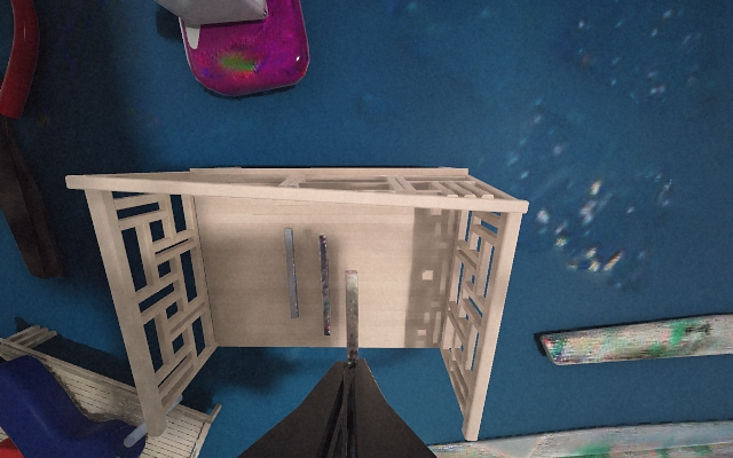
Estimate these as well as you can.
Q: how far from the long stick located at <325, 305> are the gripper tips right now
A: It measures 5.7 cm.
